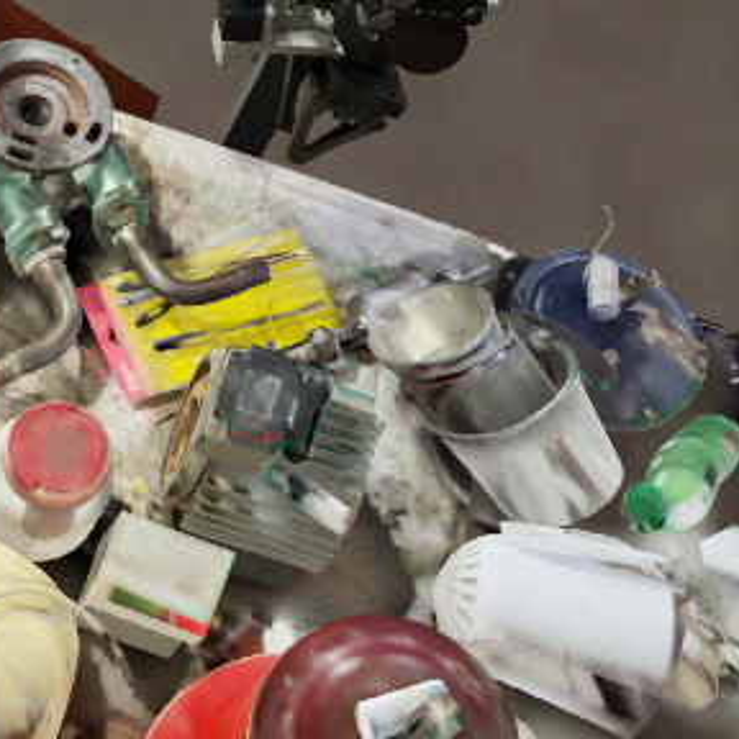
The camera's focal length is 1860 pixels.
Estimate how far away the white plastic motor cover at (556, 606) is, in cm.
137.1
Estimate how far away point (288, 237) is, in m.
1.547
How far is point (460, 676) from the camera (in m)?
1.138
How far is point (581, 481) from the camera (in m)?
1.461
